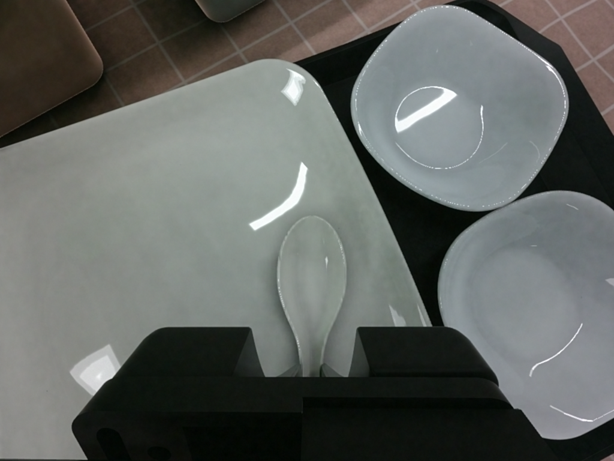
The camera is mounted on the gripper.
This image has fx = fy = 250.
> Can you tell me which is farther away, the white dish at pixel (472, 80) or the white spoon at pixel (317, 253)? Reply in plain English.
Of the white dish at pixel (472, 80) and the white spoon at pixel (317, 253), the more remote from the camera is the white dish.
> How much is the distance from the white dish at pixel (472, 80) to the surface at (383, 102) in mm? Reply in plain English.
The direct distance between the white dish at pixel (472, 80) and the surface at (383, 102) works out to 70 millimetres.
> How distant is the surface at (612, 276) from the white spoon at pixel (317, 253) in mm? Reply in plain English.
From the white spoon at pixel (317, 253) to the surface at (612, 276) it is 183 millimetres.
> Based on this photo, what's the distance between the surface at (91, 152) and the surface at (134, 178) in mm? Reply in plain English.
Measured point to point, the surface at (91, 152) and the surface at (134, 178) are 30 millimetres apart.
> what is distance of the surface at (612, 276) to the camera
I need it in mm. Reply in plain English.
The surface at (612, 276) sits 156 millimetres from the camera.
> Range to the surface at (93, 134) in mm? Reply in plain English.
The distance from the camera to the surface at (93, 134) comes out to 159 millimetres.
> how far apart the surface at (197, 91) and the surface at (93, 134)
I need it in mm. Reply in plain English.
From the surface at (197, 91) to the surface at (93, 134) it is 70 millimetres.
